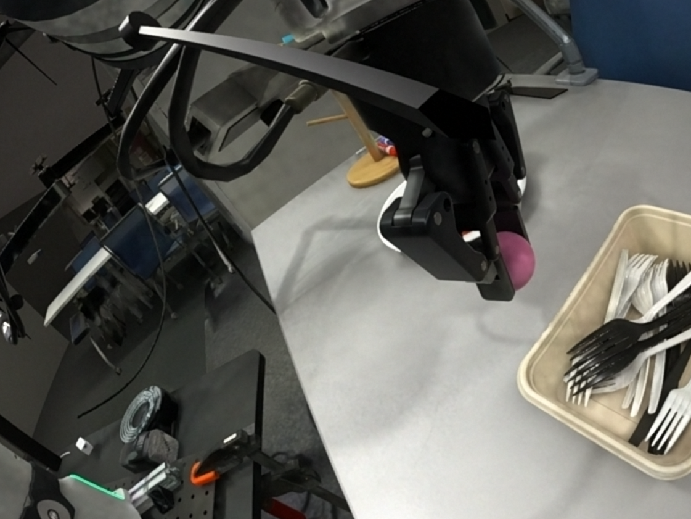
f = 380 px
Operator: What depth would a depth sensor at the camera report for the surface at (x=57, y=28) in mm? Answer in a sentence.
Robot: In this image, the depth of the surface at (x=57, y=28) is roughly 96 millimeters.
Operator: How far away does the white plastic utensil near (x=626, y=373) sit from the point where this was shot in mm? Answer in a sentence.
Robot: The white plastic utensil near (x=626, y=373) lies at roughly 228 millimeters from the camera.
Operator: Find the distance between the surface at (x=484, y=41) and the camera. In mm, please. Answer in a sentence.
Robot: The distance from the camera to the surface at (x=484, y=41) is 142 millimeters.
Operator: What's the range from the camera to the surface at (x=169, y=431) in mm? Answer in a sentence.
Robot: As far as I can tell, the surface at (x=169, y=431) is 491 millimeters from the camera.
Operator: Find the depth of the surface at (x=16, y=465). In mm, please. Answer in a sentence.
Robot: The range from the camera to the surface at (x=16, y=465) is 240 millimeters.
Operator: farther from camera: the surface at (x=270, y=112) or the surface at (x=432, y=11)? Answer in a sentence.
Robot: Between the surface at (x=270, y=112) and the surface at (x=432, y=11), the object deeper in the scene is the surface at (x=270, y=112).
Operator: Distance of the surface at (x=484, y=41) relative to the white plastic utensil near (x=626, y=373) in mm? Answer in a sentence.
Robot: The Euclidean distance from the white plastic utensil near (x=626, y=373) to the surface at (x=484, y=41) measures 255 millimeters.
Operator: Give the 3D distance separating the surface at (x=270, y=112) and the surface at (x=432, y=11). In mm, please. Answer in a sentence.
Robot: Measured point to point, the surface at (x=270, y=112) and the surface at (x=432, y=11) are 103 millimeters apart.
